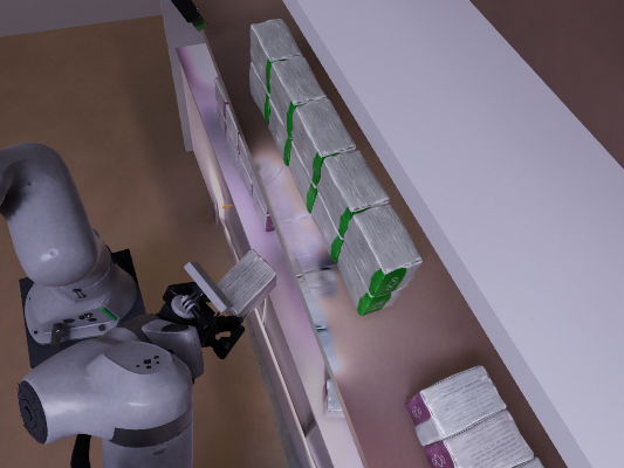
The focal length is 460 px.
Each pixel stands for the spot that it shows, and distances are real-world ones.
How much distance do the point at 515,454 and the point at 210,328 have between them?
0.405 m

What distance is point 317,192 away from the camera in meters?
0.725

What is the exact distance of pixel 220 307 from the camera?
1.945ft

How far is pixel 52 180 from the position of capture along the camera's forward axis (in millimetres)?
709

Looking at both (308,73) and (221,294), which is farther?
(308,73)

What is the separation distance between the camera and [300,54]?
771 millimetres

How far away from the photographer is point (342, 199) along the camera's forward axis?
63.1cm

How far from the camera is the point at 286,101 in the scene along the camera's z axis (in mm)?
732

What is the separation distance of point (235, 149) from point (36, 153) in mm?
535

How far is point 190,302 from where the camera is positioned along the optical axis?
0.603 m

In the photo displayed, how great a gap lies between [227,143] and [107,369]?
886 millimetres

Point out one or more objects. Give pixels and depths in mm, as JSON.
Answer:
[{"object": "pack", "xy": [262, 279], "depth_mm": 752}]

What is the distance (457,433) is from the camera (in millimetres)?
560

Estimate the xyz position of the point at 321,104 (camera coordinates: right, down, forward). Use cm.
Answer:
(1.4, -20.0, 71.1)

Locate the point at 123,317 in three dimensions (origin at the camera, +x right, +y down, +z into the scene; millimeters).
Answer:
(-409, 181, 997)

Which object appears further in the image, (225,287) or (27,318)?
(27,318)

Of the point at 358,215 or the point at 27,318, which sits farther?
the point at 27,318

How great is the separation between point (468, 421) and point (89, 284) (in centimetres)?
68.7
